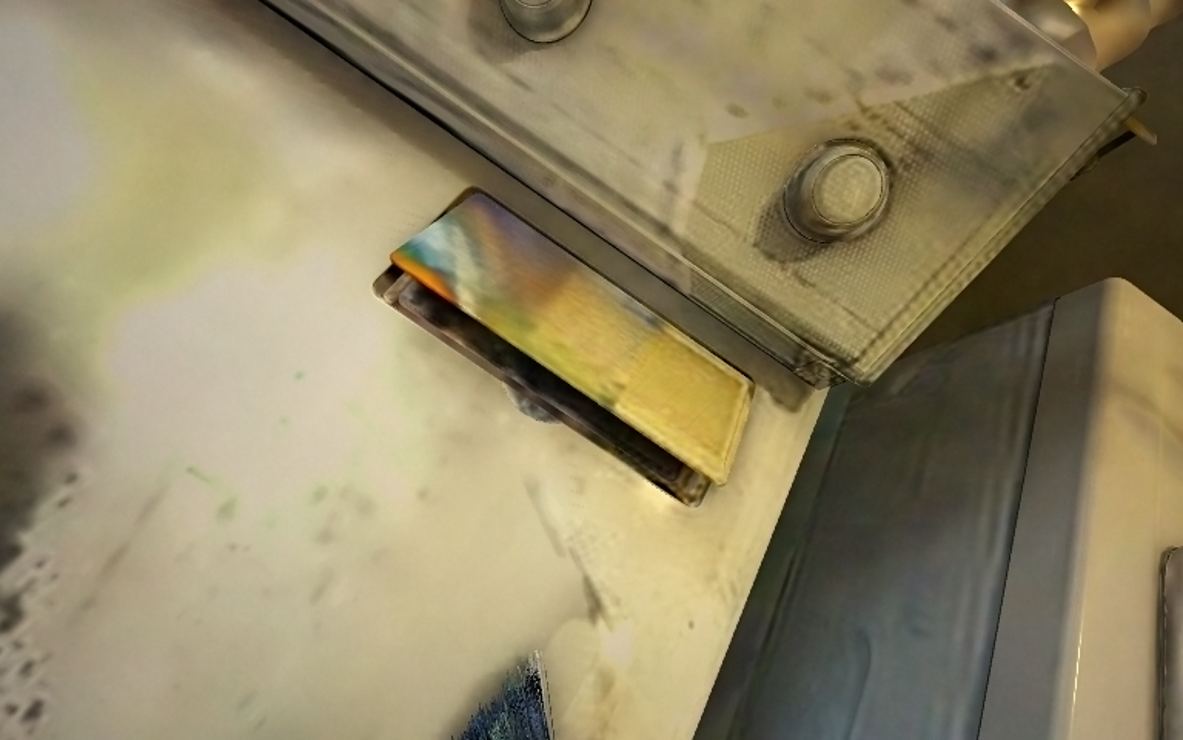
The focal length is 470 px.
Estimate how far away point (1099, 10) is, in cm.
25.1
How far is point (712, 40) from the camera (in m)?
0.236
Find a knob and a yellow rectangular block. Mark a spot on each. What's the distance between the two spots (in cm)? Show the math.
Knob: at (846, 190), depth ≈ 22.7 cm
Yellow rectangular block: at (661, 369), depth ≈ 27.9 cm
Offset across the image ≈ 11.8 cm
Depth offset = 27.9 − 22.7 = 5.2 cm
Distance = √(offset across the image² + depth offset²) = √(11.8² + 5.2²) = 12.9 cm
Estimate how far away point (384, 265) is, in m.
0.276
